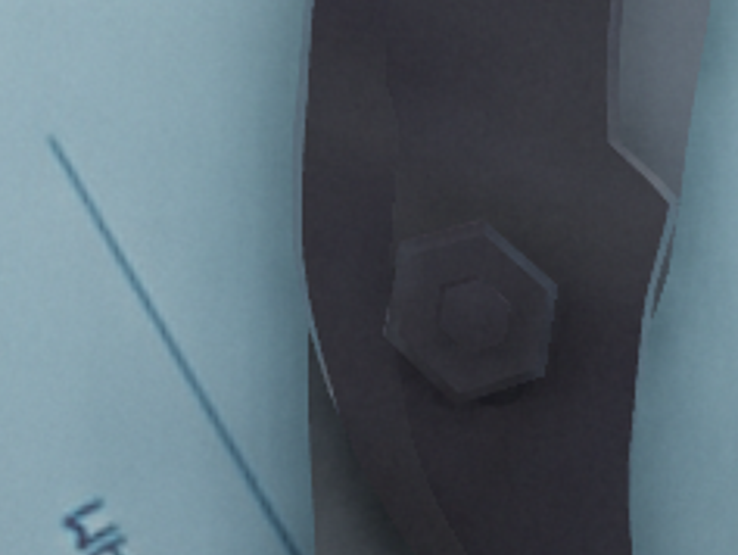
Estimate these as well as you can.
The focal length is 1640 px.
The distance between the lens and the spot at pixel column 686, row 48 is 137 millimeters.
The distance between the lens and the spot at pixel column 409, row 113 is 130 millimeters.
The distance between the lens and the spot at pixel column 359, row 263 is 131 millimeters.
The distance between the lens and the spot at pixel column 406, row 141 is 130 millimeters.
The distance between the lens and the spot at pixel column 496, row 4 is 131 millimeters.
